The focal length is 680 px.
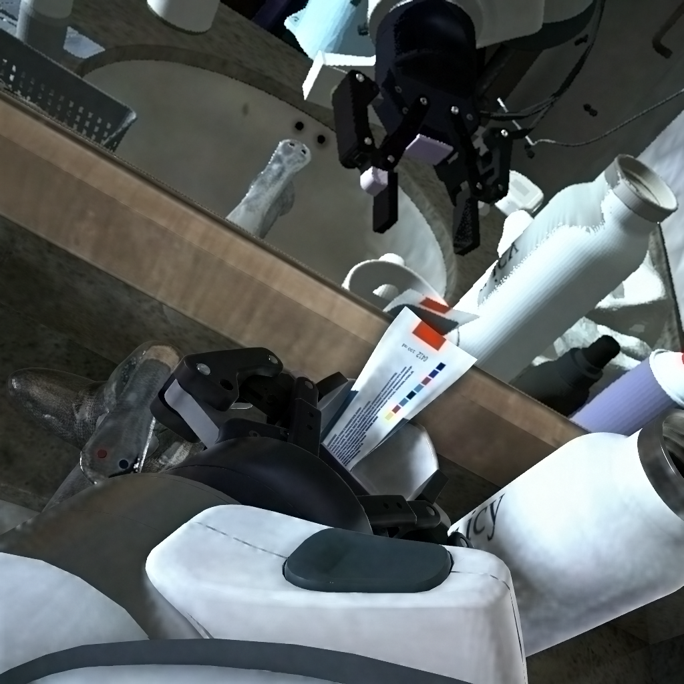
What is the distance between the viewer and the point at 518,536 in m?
0.300

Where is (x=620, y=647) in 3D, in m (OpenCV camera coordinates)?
(0.217, 0.237, 0.532)

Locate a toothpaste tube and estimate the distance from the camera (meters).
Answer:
[375, 397], 0.406 meters

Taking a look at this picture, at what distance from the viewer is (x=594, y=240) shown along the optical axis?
0.342 meters

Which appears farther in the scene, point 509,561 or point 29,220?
point 29,220

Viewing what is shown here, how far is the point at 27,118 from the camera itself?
0.362m

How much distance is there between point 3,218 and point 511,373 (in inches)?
12.35

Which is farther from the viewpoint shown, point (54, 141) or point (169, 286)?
point (169, 286)

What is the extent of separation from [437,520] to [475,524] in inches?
2.25

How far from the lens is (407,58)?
304 mm

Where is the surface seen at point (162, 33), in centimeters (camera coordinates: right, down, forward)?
(-8.4, -14.5, 32.1)

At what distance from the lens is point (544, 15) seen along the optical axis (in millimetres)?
280

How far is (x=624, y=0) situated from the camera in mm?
271

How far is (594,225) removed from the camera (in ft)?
1.105

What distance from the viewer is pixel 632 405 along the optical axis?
408 mm

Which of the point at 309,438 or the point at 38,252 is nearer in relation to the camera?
the point at 309,438

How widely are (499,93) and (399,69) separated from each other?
4.6 cm
